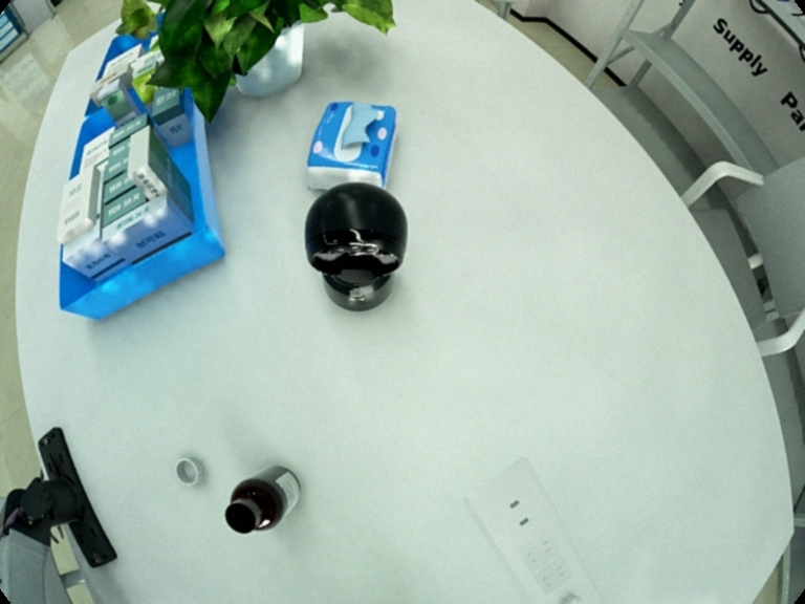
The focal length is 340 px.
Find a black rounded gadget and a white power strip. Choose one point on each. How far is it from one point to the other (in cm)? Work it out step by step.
Black rounded gadget: pixel (364, 227), depth ≈ 24.8 cm
White power strip: pixel (512, 513), depth ≈ 31.1 cm
Offset across the image ≈ 32.3 cm
Depth offset = 31.1 - 24.8 = 6.3 cm
Straight-line distance = √(offset across the image² + depth offset²) = √(32.3² + 6.3²) = 32.9 cm
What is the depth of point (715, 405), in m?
0.36
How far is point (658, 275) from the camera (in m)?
0.42
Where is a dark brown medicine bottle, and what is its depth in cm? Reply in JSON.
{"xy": [269, 500], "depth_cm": 22.4}
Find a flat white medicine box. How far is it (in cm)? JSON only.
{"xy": [74, 194], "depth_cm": 27.7}
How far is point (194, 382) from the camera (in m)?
0.33
